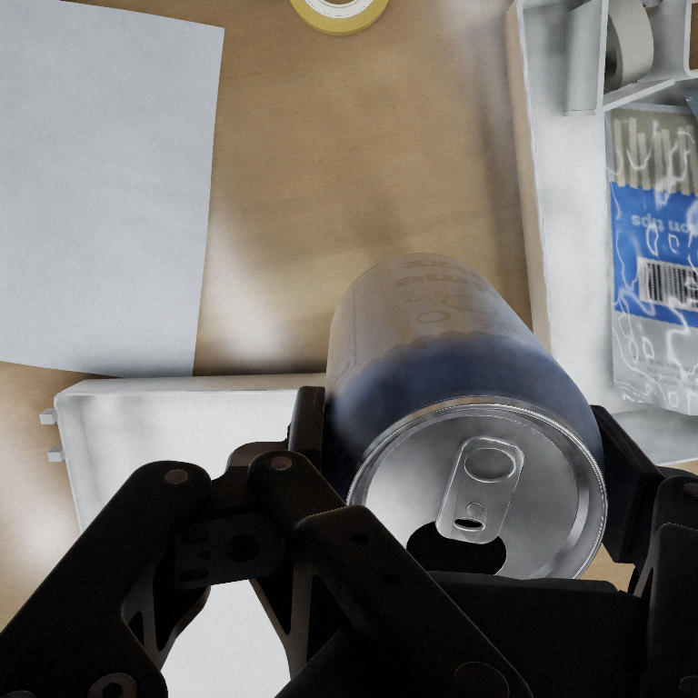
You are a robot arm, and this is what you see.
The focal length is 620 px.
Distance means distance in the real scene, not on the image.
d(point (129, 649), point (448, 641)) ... 0.038 m
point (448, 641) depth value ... 0.073 m
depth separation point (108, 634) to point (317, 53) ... 0.187 m
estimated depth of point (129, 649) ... 0.074 m
